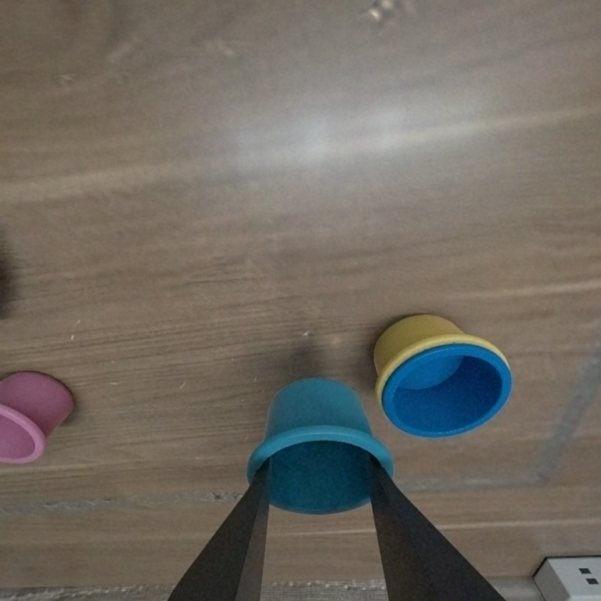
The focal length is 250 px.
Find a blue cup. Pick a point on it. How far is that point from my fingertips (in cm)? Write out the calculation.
Where the fingertips would meet: at (317, 457), depth ≈ 14.5 cm
Blue cup: at (446, 389), depth ≈ 20.5 cm
Forward = object depth − fingertip depth = 20.5 − 14.5 = 6.0 cm
Right of the fingertips ≈ 10.8 cm
Down from the fingertips ≈ -1.8 cm
Straight-line distance = √(forward² + right² + down²) = √(6.0² + 10.8² + (-1.8)²) = 12.5 cm
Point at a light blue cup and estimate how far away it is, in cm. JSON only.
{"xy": [313, 472], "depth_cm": 16.6}
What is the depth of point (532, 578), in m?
0.403
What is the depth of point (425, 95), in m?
0.138
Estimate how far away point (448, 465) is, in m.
0.280
